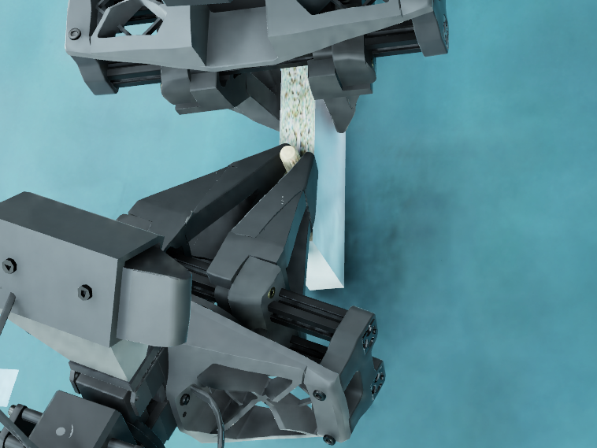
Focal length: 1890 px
* **depth reading for the point at x=80, y=327:** 63.4 centimeters.
* **larger camera distance the point at x=339, y=268 or the point at x=109, y=428:** The point at x=339, y=268.
* **the point at x=283, y=179 distance to camera:** 77.3 centimeters.
